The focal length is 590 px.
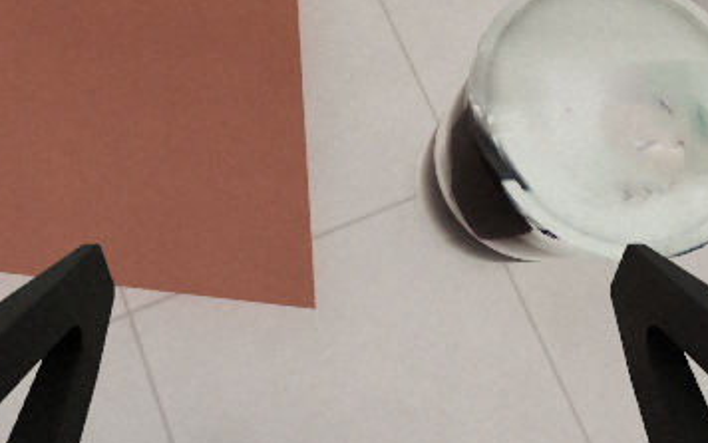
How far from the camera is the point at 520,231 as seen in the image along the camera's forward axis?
69.0cm

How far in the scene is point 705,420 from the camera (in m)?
0.10

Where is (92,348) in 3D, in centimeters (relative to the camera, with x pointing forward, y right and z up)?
(11.2, -4.8, -2.3)

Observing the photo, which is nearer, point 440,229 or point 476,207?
point 476,207

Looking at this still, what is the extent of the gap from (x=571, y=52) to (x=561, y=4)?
0.06 meters

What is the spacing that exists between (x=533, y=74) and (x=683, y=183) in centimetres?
19.9

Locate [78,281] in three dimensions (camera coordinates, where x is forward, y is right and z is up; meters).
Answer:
(0.105, -0.048, -0.010)

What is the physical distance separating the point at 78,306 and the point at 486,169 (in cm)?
55.9

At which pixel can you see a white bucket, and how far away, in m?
(615, 118), 0.647 m

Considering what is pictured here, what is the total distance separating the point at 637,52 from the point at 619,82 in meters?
0.05

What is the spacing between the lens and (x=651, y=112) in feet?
2.14

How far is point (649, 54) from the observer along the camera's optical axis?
0.66 m

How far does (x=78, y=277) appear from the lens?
0.343 ft

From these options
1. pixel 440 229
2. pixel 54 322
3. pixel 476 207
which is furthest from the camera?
pixel 440 229

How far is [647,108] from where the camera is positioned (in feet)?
2.14

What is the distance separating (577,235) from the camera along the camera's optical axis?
1.998 ft

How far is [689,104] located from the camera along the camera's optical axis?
2.164ft
